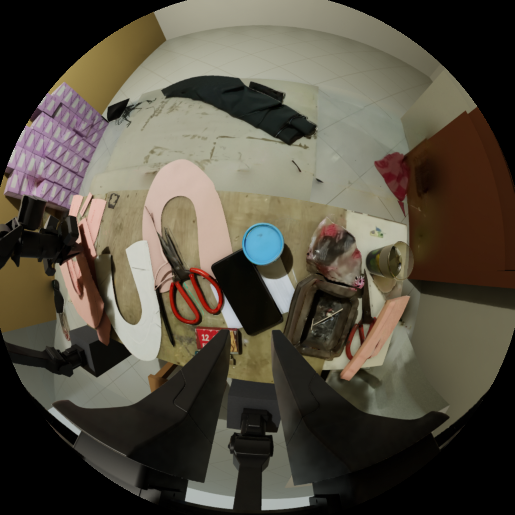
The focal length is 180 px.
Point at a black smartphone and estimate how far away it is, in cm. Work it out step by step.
Position in the image: (241, 281)
Endpoints: (227, 256), (266, 328)
Apparent size = √((266 − 227)² + (328 − 256)²) = 82 px
Physical size ≈ 16.2 cm
Distance = focal length × physical size ÷ apparent size = 180 × 16.2 ÷ 82 = 35.6 cm
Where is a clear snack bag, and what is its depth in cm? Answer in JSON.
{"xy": [328, 241], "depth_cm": 31.0}
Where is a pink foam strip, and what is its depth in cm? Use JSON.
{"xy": [388, 323], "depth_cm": 31.7}
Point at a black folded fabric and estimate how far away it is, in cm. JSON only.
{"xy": [228, 94], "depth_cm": 92.8}
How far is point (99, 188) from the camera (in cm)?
102.2
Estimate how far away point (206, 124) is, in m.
1.002
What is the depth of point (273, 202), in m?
0.359
